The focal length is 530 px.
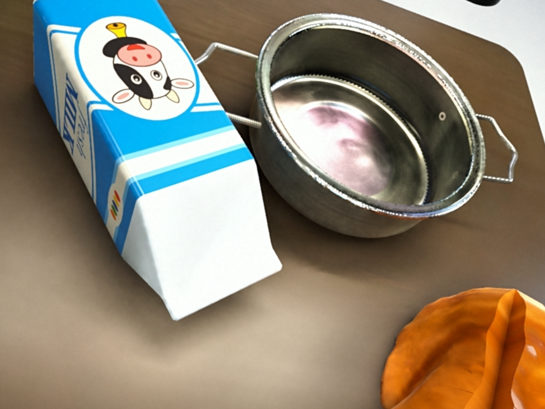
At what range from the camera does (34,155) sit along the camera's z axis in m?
0.180

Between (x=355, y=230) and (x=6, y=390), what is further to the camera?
(x=355, y=230)

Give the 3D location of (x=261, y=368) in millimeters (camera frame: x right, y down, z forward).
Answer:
(-3, 52, 170)

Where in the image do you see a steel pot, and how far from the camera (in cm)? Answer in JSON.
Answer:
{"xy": [322, 117], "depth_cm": 23.5}

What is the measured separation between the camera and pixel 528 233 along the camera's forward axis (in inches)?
9.69

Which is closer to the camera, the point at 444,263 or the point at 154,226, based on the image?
the point at 154,226

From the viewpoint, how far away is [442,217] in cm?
23.2

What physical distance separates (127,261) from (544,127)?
1710 millimetres

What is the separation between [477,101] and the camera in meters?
0.285

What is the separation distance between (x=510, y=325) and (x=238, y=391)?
0.088m

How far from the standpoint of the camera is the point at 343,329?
0.187 meters

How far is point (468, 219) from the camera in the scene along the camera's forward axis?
0.237 meters

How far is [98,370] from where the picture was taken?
0.154 metres

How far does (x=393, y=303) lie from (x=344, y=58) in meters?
0.114

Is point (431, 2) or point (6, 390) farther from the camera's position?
point (431, 2)

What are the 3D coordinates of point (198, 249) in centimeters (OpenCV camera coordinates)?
(-2.1, 1.3, 15.4)

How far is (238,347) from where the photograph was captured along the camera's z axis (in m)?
0.171

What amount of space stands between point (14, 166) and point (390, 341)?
14.2 cm
